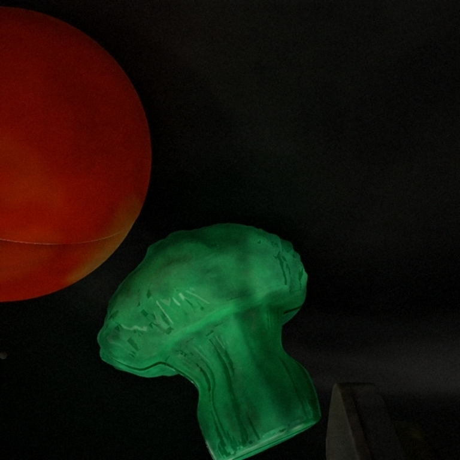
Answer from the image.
lateral correction for the green toy broccoli at [238, 280]	right
lateral correction for pixel [456, 271]	right
fingertip plane to the green toy broccoli at [238, 280]	2.2 centimetres
